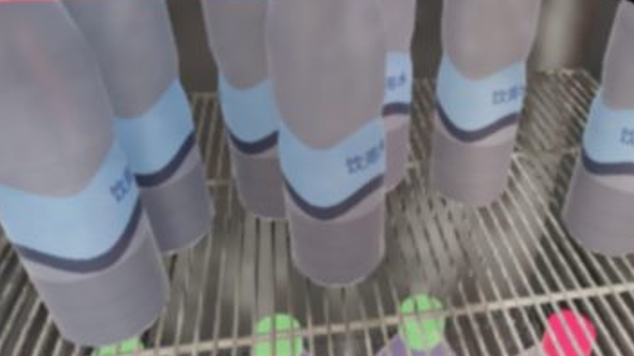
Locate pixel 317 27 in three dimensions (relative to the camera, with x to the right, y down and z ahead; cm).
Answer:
(0.2, -6.2, 21.8)

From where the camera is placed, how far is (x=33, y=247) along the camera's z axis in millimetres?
252

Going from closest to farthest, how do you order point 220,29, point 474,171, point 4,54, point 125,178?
1. point 4,54
2. point 125,178
3. point 220,29
4. point 474,171

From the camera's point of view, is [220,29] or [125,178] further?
[220,29]

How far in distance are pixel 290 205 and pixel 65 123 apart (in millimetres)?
113

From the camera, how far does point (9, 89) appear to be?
8.12 inches

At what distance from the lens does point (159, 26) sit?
273 millimetres

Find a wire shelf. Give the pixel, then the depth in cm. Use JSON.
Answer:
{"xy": [334, 328], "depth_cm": 30.2}

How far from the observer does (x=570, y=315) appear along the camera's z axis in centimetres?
35.7

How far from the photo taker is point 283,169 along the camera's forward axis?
28.0cm

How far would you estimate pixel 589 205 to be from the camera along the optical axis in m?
0.302

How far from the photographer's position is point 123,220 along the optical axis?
0.263 meters

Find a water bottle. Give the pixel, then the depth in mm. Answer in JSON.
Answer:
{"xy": [62, 193], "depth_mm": 239}

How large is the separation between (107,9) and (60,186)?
0.081m

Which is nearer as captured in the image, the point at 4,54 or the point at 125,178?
the point at 4,54

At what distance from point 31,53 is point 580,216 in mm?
293

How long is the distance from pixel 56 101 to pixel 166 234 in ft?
0.441

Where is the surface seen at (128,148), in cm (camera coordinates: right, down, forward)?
(-9.4, -1.7, 29.6)

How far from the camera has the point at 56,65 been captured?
213mm
